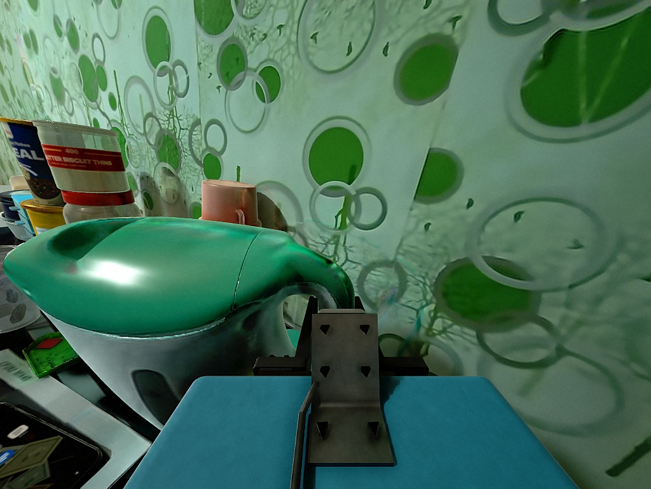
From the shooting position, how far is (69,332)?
0.095 m

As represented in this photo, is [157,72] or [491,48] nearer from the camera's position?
[491,48]

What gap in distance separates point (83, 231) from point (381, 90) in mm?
322

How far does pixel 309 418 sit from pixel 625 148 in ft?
1.106

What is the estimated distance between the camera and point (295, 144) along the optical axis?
0.327 meters

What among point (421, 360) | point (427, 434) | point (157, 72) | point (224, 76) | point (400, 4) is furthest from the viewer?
point (157, 72)

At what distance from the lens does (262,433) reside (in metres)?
0.070

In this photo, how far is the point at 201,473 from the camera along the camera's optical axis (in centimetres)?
6.1

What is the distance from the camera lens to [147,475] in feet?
0.197

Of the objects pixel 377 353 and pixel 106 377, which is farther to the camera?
pixel 106 377

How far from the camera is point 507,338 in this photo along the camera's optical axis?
0.258 metres

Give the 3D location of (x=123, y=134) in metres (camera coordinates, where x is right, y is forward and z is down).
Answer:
(-0.576, 0.560, -0.314)

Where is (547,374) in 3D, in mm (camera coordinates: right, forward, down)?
(280, 249, 164)

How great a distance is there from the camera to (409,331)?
1.041 feet

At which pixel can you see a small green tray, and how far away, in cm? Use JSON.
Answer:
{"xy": [51, 361], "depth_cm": 29.7}

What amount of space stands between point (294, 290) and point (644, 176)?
328 millimetres

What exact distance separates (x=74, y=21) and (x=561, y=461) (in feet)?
4.477

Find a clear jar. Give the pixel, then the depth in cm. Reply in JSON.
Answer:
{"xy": [84, 166], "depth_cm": 36.8}

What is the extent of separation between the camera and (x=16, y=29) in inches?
28.09
